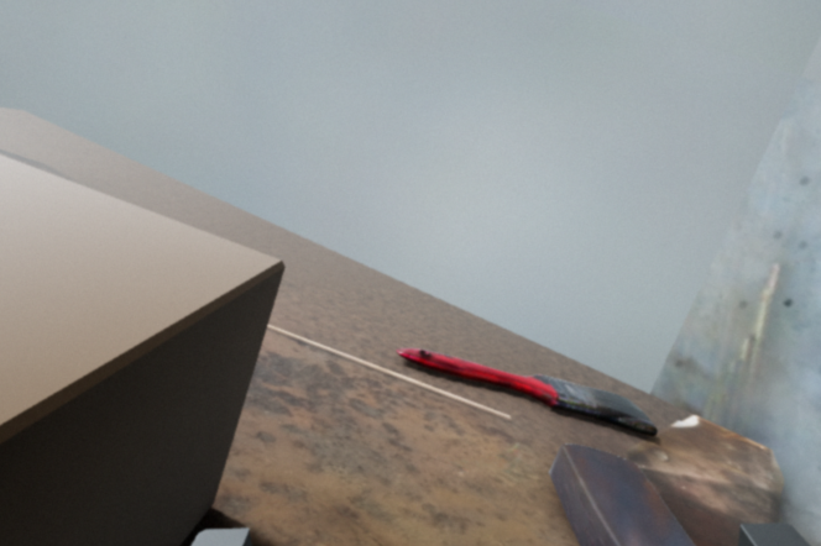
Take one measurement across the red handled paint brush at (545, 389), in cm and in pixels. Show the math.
True size ≈ 21.6 cm
Endpoints: (403, 348), (651, 420)
Apparent size = sqrt((651 - 403)^2 + (420 - 348)^2) = 258 px
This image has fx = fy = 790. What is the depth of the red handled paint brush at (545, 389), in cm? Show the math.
Depth = focal length * true size / apparent size = 790 * 21.6 / 258 = 66.1 cm
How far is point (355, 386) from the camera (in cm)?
53.1
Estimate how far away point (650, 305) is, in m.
0.796
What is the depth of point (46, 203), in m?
0.271
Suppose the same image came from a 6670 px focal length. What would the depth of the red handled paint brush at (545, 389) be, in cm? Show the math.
Depth = focal length * true size / apparent size = 6670 * 21.6 / 258 = 558.4 cm
